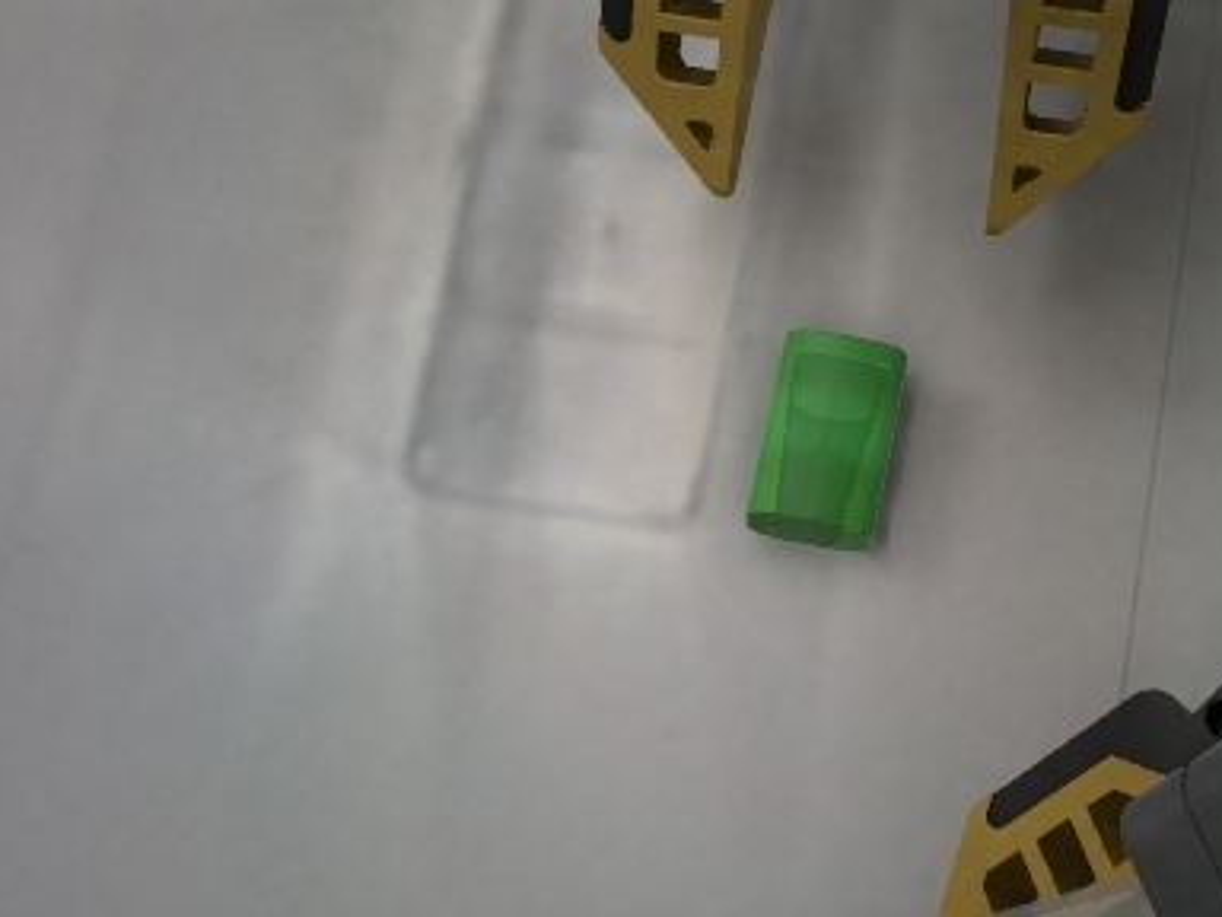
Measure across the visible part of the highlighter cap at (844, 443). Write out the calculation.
True size ~ 2.4 cm
Edge pixels: (764, 427), (890, 452)
Size in the image = sqrt((890 - 764)**2 + (452 - 427)**2) = 128 px
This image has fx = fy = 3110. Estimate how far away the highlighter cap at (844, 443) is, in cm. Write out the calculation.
Depth = focal length * true size / size in the image = 3110 * 2.4 / 128 = 58.3 cm
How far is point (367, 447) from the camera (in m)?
0.590
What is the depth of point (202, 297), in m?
0.602
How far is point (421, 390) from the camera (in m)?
0.595
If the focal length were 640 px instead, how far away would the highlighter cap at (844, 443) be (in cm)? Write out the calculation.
Depth = focal length * true size / size in the image = 640 * 2.4 / 128 = 12.0 cm
